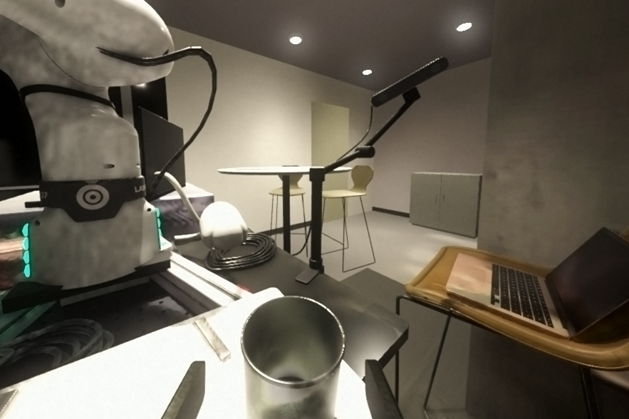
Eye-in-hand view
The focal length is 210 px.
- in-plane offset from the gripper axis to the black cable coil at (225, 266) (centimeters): 14.0 to the left, 7.6 down
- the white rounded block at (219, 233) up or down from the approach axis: down
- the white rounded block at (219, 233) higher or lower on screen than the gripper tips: higher
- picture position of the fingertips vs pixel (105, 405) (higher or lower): higher
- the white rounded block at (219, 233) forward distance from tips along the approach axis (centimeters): 35.1
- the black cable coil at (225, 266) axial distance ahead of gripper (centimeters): 30.8
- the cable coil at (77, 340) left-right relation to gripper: left
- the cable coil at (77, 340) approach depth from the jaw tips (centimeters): 11.3
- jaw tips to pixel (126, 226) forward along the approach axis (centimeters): 19.5
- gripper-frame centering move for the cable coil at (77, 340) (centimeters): 24.0 to the left, 7.8 down
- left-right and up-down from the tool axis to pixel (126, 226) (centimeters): 24.9 to the left, 3.3 up
